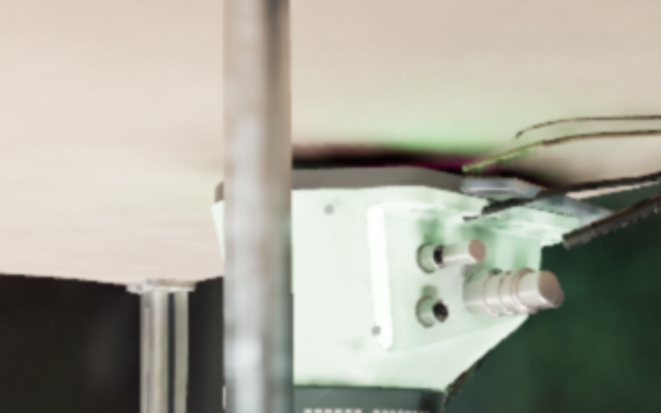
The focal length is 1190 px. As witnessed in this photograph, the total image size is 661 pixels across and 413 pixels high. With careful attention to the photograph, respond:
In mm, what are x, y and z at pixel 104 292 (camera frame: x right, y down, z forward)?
(-252, 96, 1324)

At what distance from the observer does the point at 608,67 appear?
513mm

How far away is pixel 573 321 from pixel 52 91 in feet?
1.31

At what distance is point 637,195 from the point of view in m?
0.76

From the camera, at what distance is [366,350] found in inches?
25.07

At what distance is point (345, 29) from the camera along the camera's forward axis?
47.0 centimetres

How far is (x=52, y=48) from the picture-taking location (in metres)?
0.50

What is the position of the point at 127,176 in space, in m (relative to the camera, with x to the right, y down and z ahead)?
(-0.127, -0.018, 0.752)

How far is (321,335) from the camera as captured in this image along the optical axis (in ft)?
2.11

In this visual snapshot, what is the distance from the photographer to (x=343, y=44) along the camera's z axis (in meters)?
0.49

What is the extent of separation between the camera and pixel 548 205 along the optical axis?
0.69m

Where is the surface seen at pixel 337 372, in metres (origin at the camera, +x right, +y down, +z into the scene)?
(0.004, 0.090, 0.640)

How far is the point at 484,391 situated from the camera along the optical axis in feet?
2.86
